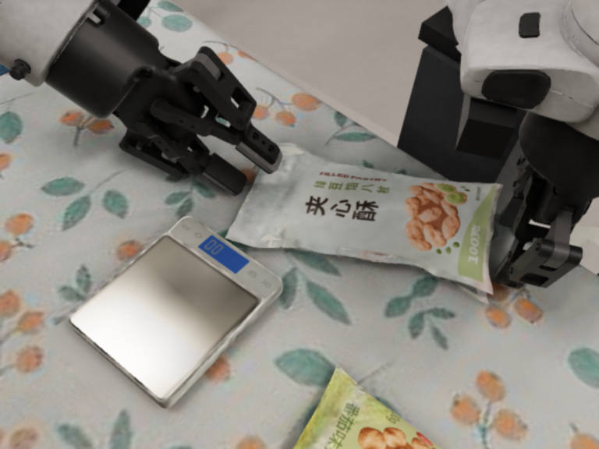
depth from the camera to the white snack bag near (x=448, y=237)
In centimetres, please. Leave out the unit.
41.2
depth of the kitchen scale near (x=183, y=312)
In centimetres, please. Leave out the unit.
39.1
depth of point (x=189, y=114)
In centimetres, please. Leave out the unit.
39.5
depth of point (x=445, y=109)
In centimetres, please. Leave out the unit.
62.9
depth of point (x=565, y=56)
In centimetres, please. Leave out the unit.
26.2
